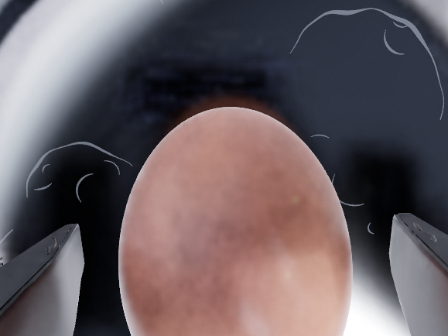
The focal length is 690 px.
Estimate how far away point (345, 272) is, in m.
0.12
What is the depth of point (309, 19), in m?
0.14
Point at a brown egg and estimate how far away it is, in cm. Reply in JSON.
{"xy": [217, 282], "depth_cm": 10.6}
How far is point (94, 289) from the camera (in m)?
0.15
